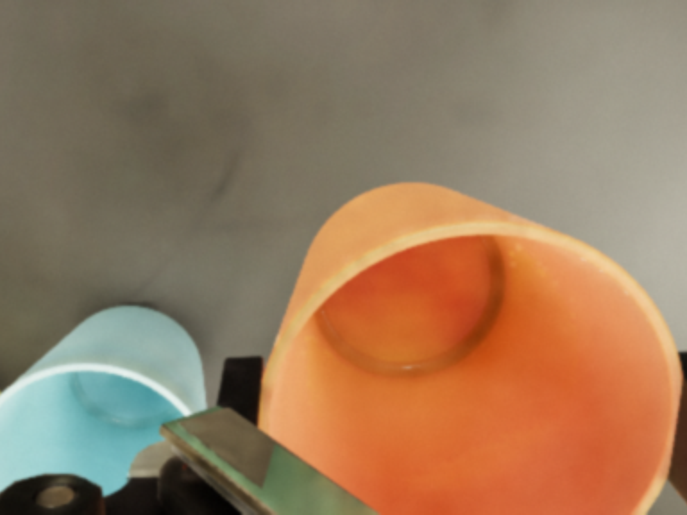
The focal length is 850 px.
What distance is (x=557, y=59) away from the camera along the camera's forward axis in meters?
0.33

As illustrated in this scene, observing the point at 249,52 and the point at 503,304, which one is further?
the point at 249,52

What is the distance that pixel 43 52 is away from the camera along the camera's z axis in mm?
309

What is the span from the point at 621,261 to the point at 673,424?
20.6 cm

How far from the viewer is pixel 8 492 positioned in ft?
0.35

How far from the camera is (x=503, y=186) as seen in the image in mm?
338

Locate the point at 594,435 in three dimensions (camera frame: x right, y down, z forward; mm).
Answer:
(52, 37, 178)

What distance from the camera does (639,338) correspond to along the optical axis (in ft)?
0.52

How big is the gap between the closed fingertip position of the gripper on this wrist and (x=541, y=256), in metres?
0.04

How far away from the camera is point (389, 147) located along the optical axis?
330mm

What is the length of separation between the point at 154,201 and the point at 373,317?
0.440 ft

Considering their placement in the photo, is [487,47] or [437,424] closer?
[437,424]

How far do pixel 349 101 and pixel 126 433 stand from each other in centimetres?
16.3

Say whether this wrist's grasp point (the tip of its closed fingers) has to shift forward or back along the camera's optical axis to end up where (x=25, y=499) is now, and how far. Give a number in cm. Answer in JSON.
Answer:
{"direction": "back", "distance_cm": 6.6}

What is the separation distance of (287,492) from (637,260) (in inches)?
11.29

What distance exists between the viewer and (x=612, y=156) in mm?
337

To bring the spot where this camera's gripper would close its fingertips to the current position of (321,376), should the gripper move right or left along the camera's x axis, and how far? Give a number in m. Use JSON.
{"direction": "left", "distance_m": 0.027}

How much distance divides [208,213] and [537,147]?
0.13m

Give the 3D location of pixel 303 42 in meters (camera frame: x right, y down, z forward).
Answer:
(-0.015, -0.080, 0.315)

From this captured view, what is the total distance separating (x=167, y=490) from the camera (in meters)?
0.11

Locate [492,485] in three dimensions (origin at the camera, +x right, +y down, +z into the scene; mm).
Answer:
(33, 51, 189)

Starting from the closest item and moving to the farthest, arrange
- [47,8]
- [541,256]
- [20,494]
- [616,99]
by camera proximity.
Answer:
[20,494], [541,256], [47,8], [616,99]

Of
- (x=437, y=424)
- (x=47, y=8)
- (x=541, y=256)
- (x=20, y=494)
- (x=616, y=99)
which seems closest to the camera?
(x=20, y=494)

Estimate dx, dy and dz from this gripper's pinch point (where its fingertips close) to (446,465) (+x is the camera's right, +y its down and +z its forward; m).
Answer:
(0.003, 0.024, 0.026)

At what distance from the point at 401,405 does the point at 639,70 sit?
182 millimetres

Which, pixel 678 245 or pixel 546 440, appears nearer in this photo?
pixel 546 440

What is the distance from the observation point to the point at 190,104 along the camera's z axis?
1.047 ft
